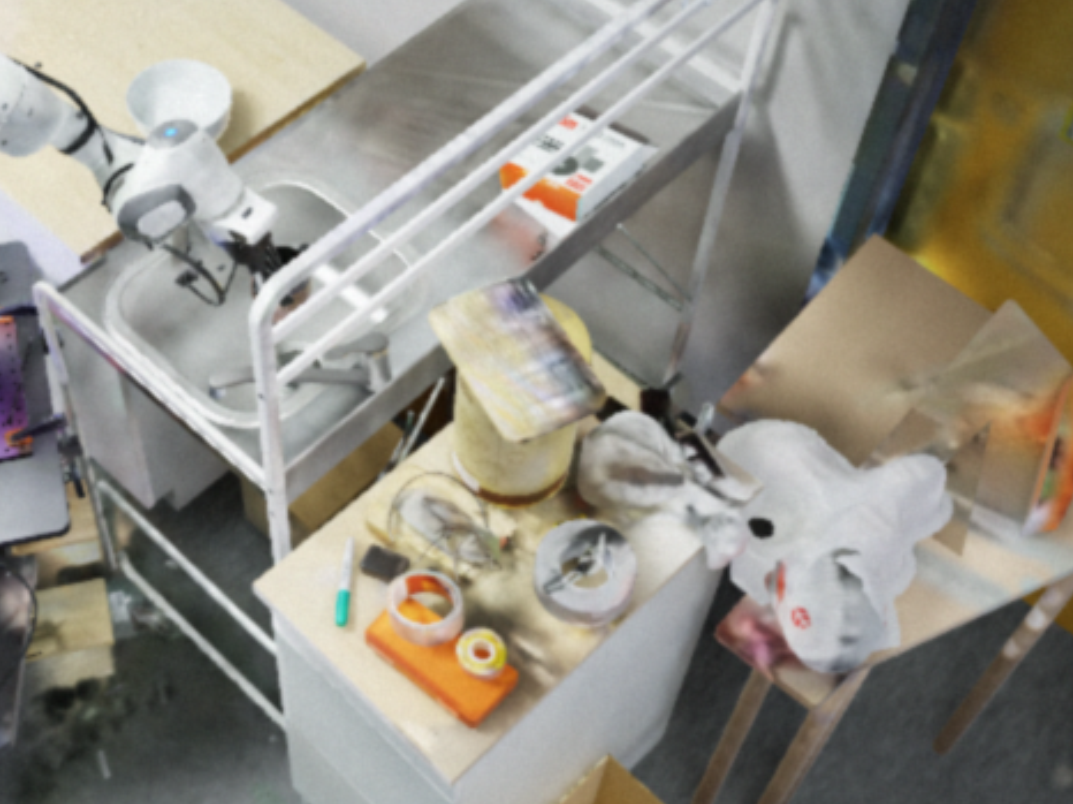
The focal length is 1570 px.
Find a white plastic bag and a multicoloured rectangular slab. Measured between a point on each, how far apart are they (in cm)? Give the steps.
White plastic bag: at (825, 563), depth ≈ 217.6 cm
Multicoloured rectangular slab: at (498, 360), depth ≈ 206.6 cm
Gap in the image plane ≈ 53.5 cm
Depth gap = 217.6 - 206.6 = 11.0 cm
Distance = √(gap in the image plane² + depth gap²) = √(53.5² + 11.0²) = 54.6 cm
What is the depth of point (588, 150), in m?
2.566
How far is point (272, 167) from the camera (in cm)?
265.6
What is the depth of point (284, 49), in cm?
281.0
